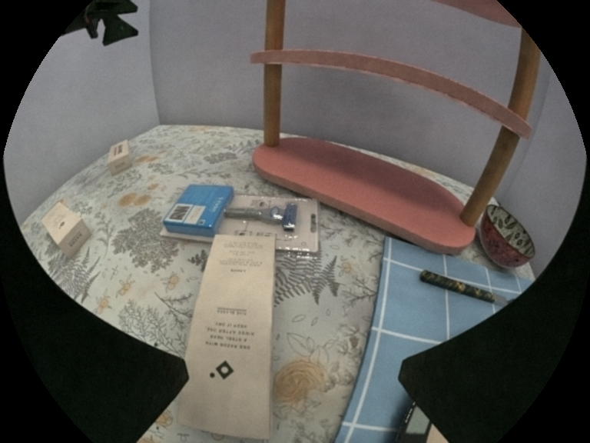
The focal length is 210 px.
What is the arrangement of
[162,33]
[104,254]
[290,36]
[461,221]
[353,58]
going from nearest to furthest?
[353,58] → [104,254] → [461,221] → [290,36] → [162,33]

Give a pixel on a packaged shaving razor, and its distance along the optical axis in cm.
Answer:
[289,229], 21.8 cm

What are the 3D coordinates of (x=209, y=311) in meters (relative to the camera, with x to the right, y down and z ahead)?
(-0.060, 0.063, 0.128)

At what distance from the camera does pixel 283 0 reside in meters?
0.184

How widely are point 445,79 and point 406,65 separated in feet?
0.119

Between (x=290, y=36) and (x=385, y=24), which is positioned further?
(x=290, y=36)

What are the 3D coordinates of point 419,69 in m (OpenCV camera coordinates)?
(0.106, -0.129, 0.119)

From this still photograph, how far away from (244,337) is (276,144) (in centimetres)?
32.7

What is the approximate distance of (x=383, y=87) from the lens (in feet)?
1.174

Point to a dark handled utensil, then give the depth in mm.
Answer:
[438,281], 174 mm

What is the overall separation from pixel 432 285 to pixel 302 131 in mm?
459

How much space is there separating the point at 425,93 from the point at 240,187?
432mm

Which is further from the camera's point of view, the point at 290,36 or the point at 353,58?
the point at 290,36

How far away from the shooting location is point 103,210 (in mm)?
246

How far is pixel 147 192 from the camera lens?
0.934 feet

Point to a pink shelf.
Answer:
[288, 159]

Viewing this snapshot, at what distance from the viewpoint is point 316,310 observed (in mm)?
169

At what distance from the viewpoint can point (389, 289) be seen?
177mm

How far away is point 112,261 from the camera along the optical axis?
0.181 meters

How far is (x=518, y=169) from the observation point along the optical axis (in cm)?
29.8

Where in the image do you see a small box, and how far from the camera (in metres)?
(69, 236), 0.163 metres
